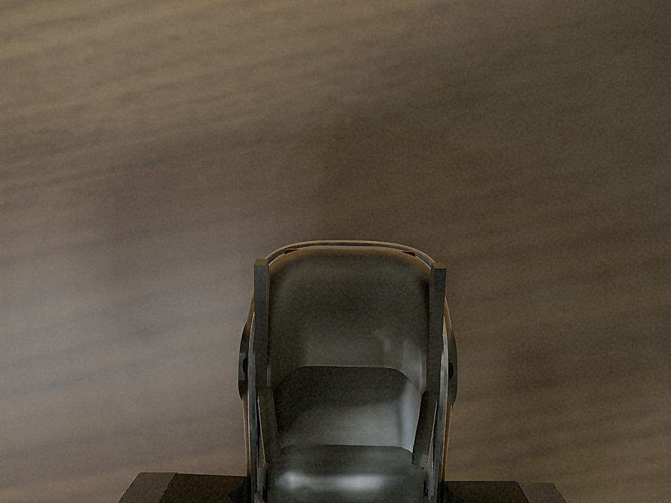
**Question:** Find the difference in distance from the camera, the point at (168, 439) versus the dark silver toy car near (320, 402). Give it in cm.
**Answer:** Around 6.5 cm.

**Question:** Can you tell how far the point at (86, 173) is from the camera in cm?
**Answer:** Around 13.4 cm.

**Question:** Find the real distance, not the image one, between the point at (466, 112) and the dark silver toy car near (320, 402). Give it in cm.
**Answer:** Around 7.9 cm.

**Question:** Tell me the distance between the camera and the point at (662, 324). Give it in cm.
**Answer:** Around 13.5 cm.

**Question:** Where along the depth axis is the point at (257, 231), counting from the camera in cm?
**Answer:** Around 13.5 cm.

